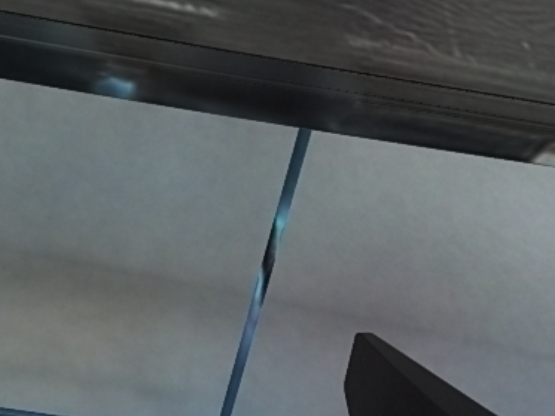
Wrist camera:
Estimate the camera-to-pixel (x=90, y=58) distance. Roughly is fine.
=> Roughly 0.19 metres
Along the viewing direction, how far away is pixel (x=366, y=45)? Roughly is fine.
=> Roughly 0.22 metres
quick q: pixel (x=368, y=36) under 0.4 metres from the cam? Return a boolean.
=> True
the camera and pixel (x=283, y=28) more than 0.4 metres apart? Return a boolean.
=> False
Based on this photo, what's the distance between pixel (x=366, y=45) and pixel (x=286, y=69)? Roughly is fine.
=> Roughly 0.03 metres
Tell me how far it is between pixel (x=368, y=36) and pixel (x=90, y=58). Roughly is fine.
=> Roughly 0.10 metres
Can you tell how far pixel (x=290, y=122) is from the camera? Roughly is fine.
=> Roughly 0.22 metres
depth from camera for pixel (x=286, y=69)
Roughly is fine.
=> Roughly 0.21 metres
